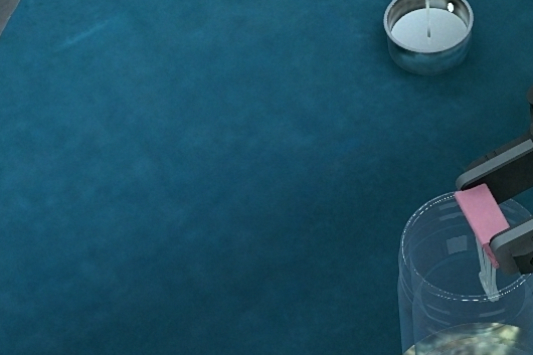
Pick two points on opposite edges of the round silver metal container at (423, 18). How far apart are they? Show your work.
True size ≈ 4.8 cm
Opposite edges: (386, 31), (471, 31)
Size in pixels = 471 - 386 = 85 px
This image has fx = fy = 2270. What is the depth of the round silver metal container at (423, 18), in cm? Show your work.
Depth = focal length * true size / size in pixels = 2270 * 4.8 / 85 = 128.2 cm
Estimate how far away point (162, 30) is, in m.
1.34
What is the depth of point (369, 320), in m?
1.19
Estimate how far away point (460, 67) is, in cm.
129.4
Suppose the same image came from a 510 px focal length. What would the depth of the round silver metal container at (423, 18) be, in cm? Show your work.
Depth = focal length * true size / size in pixels = 510 * 4.8 / 85 = 28.8 cm
